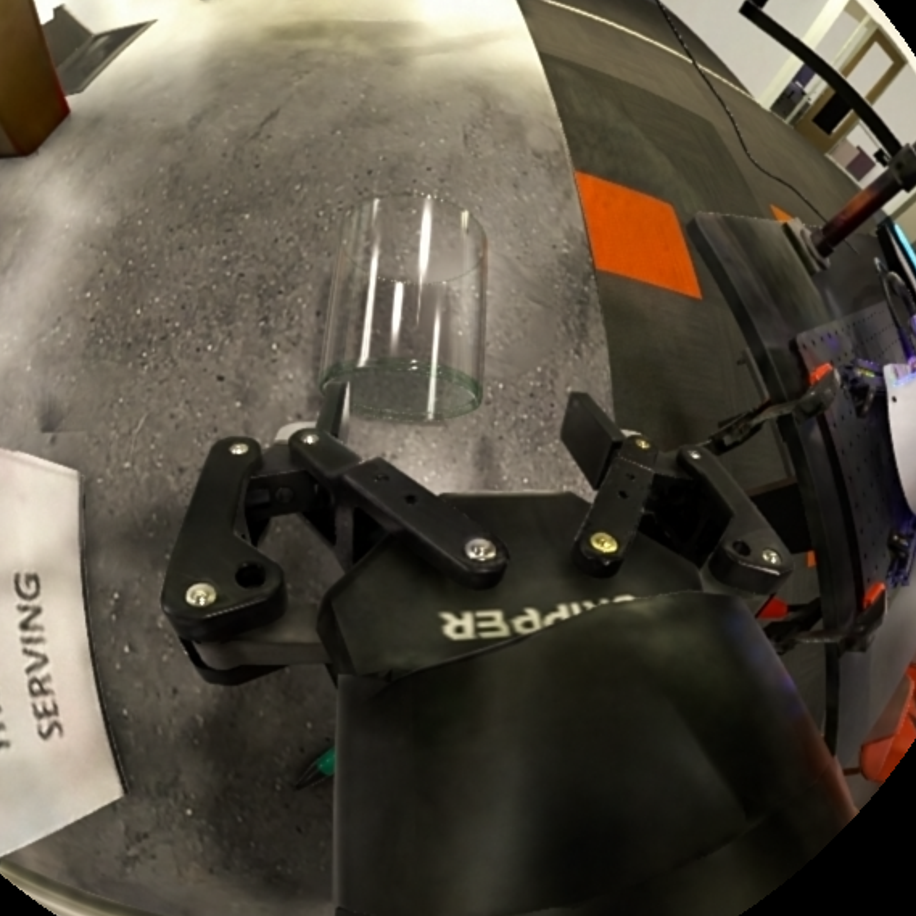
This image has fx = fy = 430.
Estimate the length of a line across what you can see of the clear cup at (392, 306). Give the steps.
Real size ≈ 7.1 cm
Edges: (328, 305), (485, 309)
Apparent size = √((485 - 328)² + (309 - 305)²) = 157 px
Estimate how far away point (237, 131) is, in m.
0.302
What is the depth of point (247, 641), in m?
0.064
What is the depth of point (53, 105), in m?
0.277
